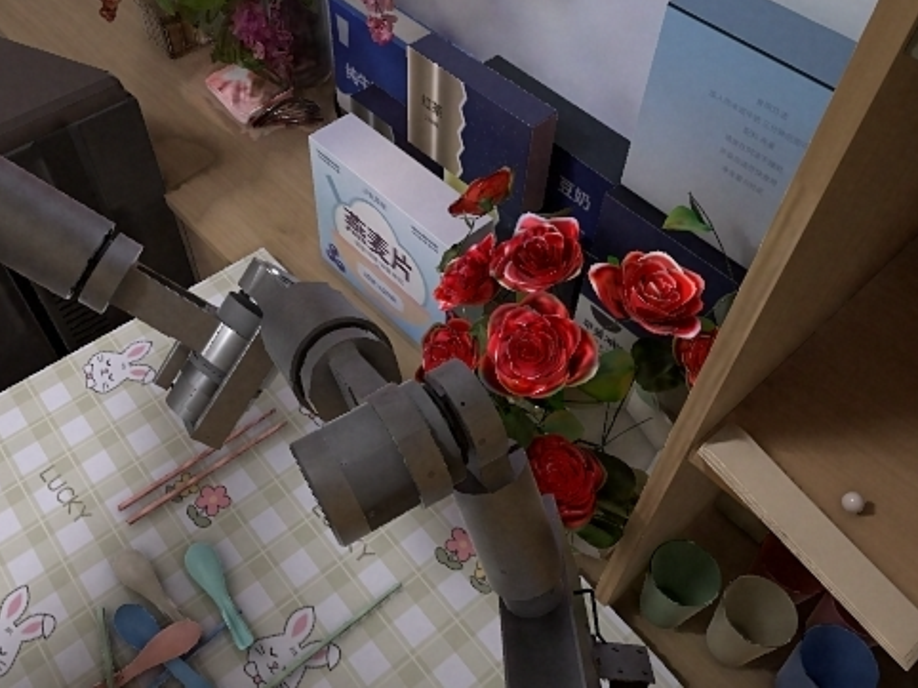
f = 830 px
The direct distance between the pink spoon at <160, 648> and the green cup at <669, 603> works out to 52 centimeters.
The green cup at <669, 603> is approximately 7 centimeters in width.
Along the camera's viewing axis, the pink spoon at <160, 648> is 86 centimeters out.
